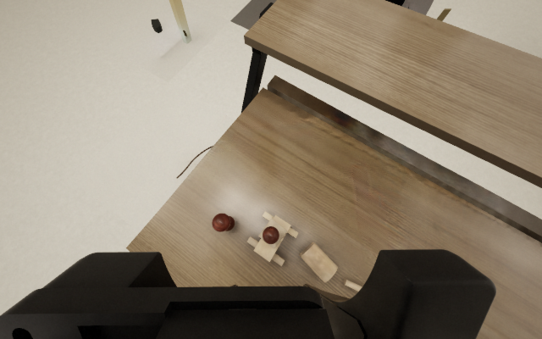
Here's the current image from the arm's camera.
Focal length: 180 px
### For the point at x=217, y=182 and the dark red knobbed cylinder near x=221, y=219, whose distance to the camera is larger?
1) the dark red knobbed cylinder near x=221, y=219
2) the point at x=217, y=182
2) the point at x=217, y=182

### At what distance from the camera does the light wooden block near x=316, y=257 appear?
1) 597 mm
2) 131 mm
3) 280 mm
3) 280 mm

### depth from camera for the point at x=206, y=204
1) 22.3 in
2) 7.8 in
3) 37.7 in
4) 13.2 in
4) 13.2 in

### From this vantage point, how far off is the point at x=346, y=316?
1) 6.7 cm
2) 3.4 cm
1) 6.7 cm

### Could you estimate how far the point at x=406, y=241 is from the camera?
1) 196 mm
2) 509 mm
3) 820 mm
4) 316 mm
4) 316 mm

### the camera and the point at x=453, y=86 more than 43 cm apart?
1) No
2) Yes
1) No

